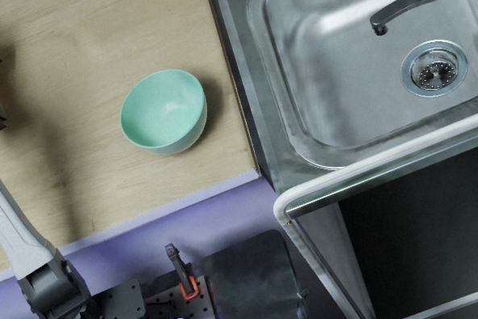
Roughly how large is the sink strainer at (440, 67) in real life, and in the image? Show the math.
Real size ≈ 8.1 cm
Edge pixels: (411, 78), (457, 62)
Size in the image = √((457 - 411)² + (78 - 62)²) = 49 px
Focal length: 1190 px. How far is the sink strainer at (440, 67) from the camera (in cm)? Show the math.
Distance = focal length · real size / size in the image = 1190 · 8.1 / 49 = 196.7 cm
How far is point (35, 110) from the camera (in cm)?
214.2
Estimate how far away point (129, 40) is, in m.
2.135
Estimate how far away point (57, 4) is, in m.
2.254
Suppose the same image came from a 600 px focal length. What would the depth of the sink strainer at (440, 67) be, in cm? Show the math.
Distance = focal length · real size / size in the image = 600 · 8.1 / 49 = 99.2 cm
